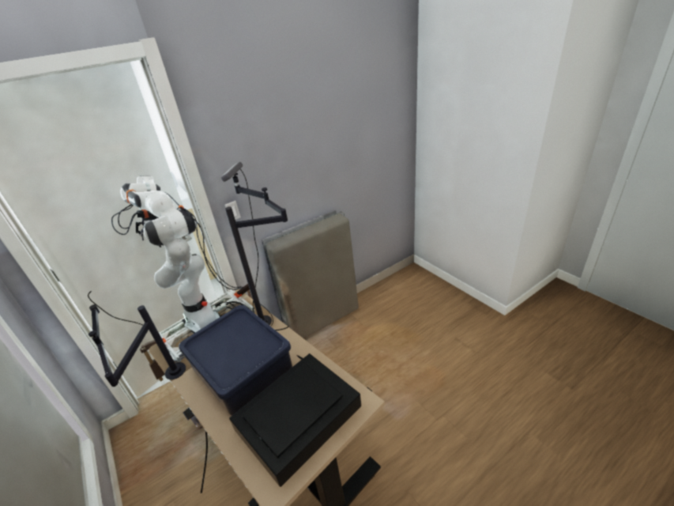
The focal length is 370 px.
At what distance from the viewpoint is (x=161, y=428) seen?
7.740 ft

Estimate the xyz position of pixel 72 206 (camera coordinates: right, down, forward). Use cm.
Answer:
(-139.7, -24.3, 189.4)

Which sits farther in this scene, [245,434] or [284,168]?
[284,168]

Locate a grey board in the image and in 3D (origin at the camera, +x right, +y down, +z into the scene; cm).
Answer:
(297, 227), at (-28.1, -17.8, 257.1)

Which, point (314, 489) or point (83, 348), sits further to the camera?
point (83, 348)

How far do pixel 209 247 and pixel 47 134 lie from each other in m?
1.002

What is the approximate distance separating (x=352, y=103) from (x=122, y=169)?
1.484m

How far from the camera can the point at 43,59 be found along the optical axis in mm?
1464

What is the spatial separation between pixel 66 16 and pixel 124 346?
1.829 m

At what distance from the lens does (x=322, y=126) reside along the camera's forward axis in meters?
2.414

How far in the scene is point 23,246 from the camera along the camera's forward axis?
5.547 ft

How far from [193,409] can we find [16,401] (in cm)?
65.3

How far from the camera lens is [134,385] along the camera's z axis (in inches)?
98.36

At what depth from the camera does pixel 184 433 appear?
2.320 m

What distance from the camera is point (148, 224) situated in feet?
5.078

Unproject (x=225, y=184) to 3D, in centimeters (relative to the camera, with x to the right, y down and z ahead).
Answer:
(-67.1, -40.8, 218.7)

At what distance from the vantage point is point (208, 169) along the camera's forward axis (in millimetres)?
2093

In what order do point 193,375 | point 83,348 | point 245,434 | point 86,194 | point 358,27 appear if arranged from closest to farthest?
point 245,434 < point 193,375 < point 86,194 < point 83,348 < point 358,27

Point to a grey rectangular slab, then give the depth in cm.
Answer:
(303, 286), 264.6 cm
